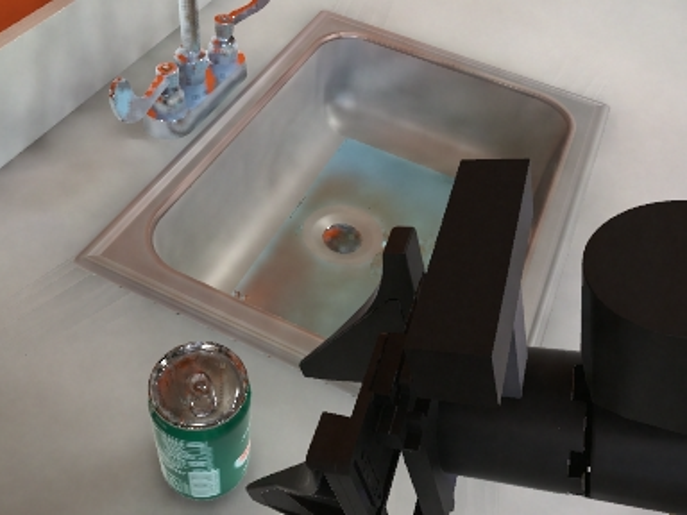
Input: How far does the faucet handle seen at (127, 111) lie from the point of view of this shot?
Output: 532 millimetres
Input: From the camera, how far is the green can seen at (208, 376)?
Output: 354 millimetres
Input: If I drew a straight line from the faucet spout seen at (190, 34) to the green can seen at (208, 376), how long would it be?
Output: 388 millimetres
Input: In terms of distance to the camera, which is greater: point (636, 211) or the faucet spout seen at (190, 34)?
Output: The faucet spout seen at (190, 34)
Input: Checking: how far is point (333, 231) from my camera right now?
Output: 747 millimetres
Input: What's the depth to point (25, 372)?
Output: 454 millimetres
